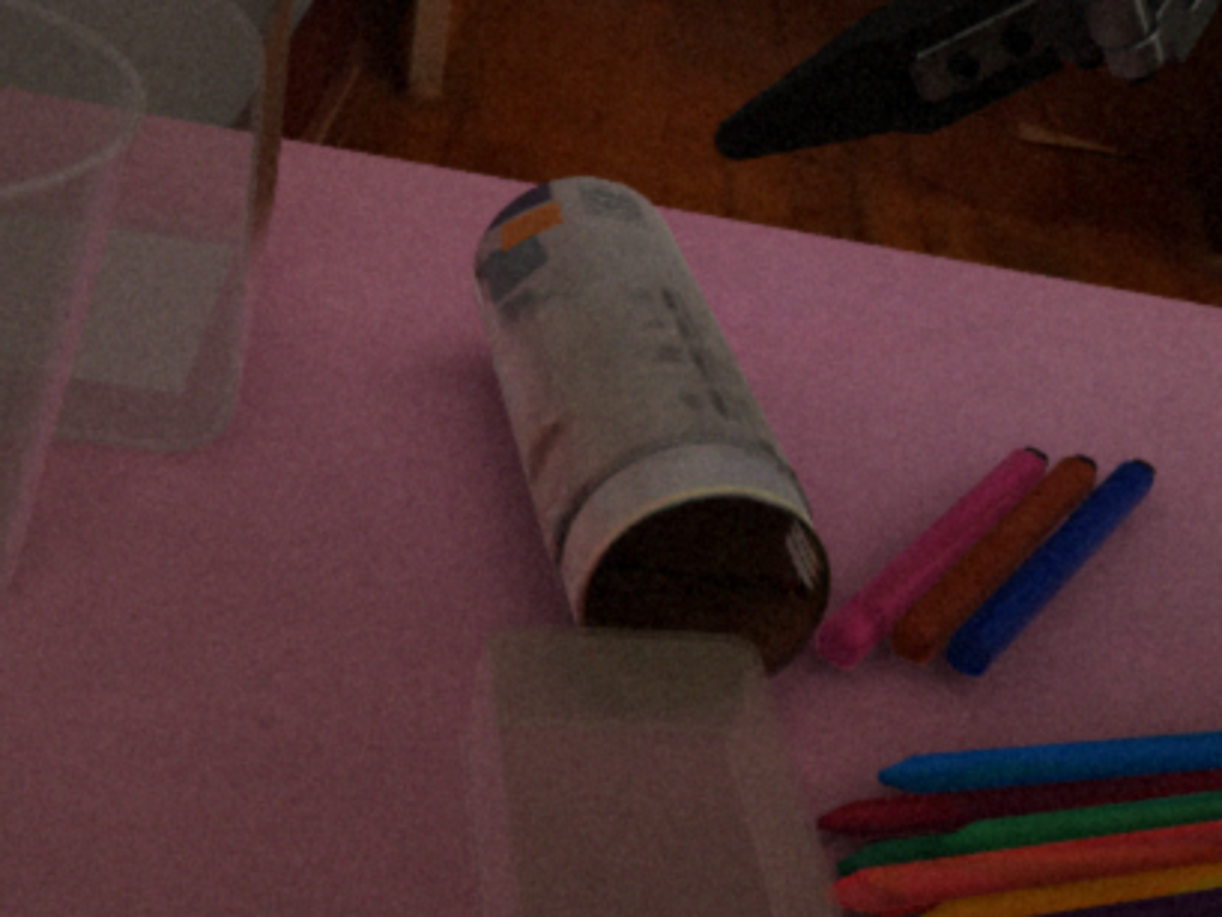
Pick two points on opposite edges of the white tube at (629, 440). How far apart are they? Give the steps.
Real span: about 6.0 cm
Edge pixels: (526, 478), (755, 396)
Span in the image = sqrt((755 - 526)^2 + (478 - 396)^2) = 243 px
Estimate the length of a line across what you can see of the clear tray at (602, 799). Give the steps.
Real span: about 7.2 cm
Edge pixels: (469, 840), (815, 831)
Span in the image = sqrt((815 - 469)^2 + (840 - 831)^2) = 346 px
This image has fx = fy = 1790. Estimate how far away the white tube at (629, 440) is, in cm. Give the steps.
Distance from the camera = focal length * real span / span in the image = 1790 * 6.0 / 243 = 44.2 cm
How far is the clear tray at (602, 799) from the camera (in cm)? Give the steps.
Distance from the camera = focal length * real span / span in the image = 1790 * 7.2 / 346 = 37.2 cm
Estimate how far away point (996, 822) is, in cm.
38.4
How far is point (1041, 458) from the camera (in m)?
0.54
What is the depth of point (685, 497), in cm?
38.8
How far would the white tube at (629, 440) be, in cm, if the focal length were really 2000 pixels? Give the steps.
Distance from the camera = focal length * real span / span in the image = 2000 * 6.0 / 243 = 49.4 cm
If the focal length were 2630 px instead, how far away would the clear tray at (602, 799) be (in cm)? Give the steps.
Distance from the camera = focal length * real span / span in the image = 2630 * 7.2 / 346 = 54.7 cm
